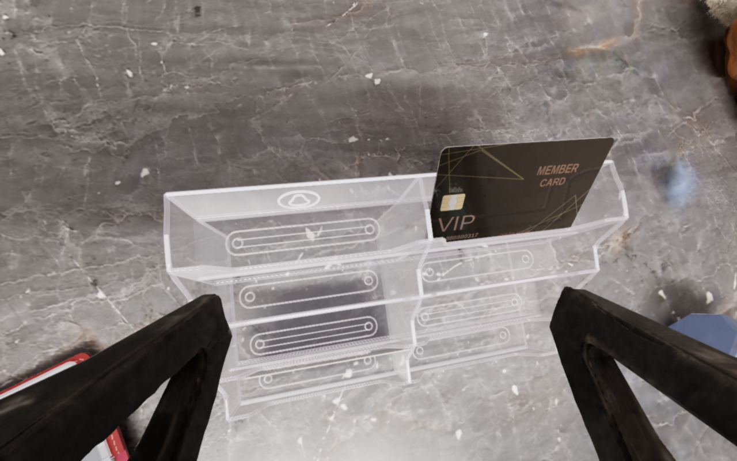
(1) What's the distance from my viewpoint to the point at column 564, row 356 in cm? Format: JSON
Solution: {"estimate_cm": 9.0}
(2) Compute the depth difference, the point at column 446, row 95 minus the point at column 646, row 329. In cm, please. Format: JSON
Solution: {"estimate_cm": 19.6}
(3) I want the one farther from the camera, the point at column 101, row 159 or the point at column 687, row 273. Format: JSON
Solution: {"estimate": "point at column 687, row 273"}
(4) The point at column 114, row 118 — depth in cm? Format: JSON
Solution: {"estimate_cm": 21.4}
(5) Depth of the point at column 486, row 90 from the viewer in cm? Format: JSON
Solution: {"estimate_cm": 26.9}
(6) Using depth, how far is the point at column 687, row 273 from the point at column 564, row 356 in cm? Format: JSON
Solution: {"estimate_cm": 28.5}
